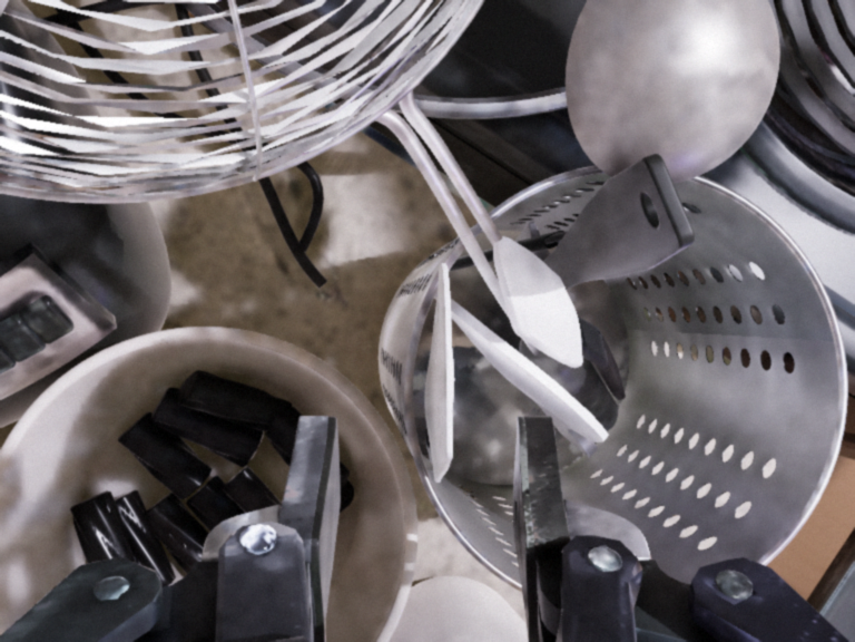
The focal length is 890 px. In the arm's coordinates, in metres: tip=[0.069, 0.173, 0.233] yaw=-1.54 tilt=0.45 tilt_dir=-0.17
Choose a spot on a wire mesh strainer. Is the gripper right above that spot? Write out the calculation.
Wire mesh strainer: at (346, 120)
Where the gripper would land: (377, 376)
Gap right in the image: about -0.015 m
Gap up in the image: about 0.062 m
Image right, in the arm's axes = (cos(yaw), sin(yaw)) = (cos(-1.54), sin(-1.54)) = (0.031, -1.000)
Image up, in the arm's axes = (-sin(yaw), cos(yaw)) = (1.000, 0.031)
Move = gap right * image right + gap up * image up = -0.015 * (0.031, -1.000) + 0.062 * (1.000, 0.031) = (0.062, 0.017) m
Goal = tip + move = (0.069, 0.173) + (0.062, 0.017) = (0.131, 0.190) m
Distance to move = sqrt(0.062^2 + 0.017^2) = 0.064 m
Lined up (within 0.02 m)? 0.064 >= 0.02, so no
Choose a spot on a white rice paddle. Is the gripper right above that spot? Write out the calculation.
White rice paddle: at (554, 401)
Where the gripper would land: (377, 376)
Gap right in the image: about 0.042 m
Gap up in the image: about 0.004 m
Image right, in the arm's axes = (cos(yaw), sin(yaw)) = (cos(-1.54), sin(-1.54)) = (0.031, -1.000)
Image up, in the arm's axes = (-sin(yaw), cos(yaw)) = (1.000, 0.031)
Move = gap right * image right + gap up * image up = 0.042 * (0.031, -1.000) + 0.004 * (1.000, 0.031) = (0.005, -0.042) m
Goal = tip + move = (0.069, 0.173) + (0.005, -0.042) = (0.074, 0.131) m
Distance to move = sqrt(0.005^2 + (-0.042)^2) = 0.042 m
Lined up (within 0.02 m)? 0.042 >= 0.02, so no
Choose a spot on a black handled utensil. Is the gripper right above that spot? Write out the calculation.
Black handled utensil: at (639, 223)
Where the gripper would land: (377, 376)
Gap right in the image: about 0.043 m
Gap up in the image: about 0.047 m
Image right, in the arm's axes = (cos(yaw), sin(yaw)) = (cos(-1.54), sin(-1.54)) = (0.031, -1.000)
Image up, in the arm's axes = (-sin(yaw), cos(yaw)) = (1.000, 0.031)
Move = gap right * image right + gap up * image up = 0.043 * (0.031, -1.000) + 0.047 * (1.000, 0.031) = (0.048, -0.042) m
Goal = tip + move = (0.069, 0.173) + (0.048, -0.042) = (0.117, 0.131) m
Distance to move = sqrt(0.048^2 + (-0.042)^2) = 0.064 m
Lined up (within 0.02 m)? 0.064 >= 0.02, so no
